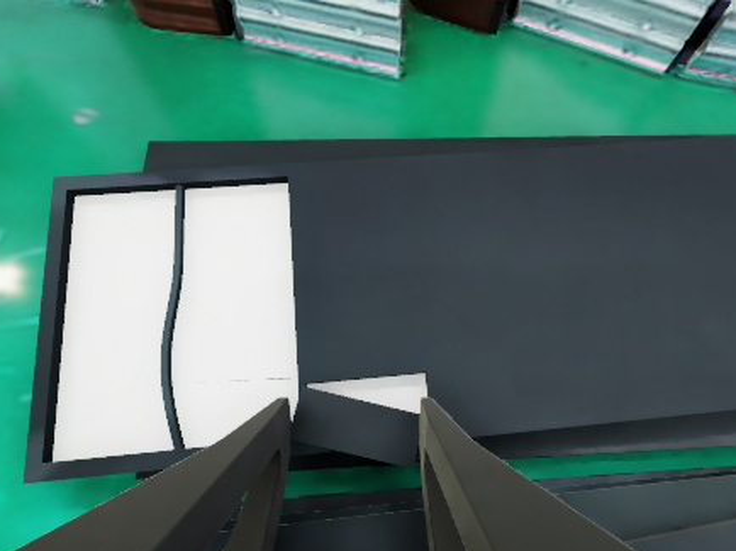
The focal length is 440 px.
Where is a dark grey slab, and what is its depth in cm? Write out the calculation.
Location: (346, 422)
Endpoints: (295, 412), (418, 441)
Apparent size = √((418 − 295)² + (441 − 412)²) = 126 px
True size ≈ 3.6 cm
Depth = focal length × true size / apparent size = 440 × 3.6 / 126 = 12.6 cm
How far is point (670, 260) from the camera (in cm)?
14.7
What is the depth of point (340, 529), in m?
0.116
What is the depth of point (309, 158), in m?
0.169
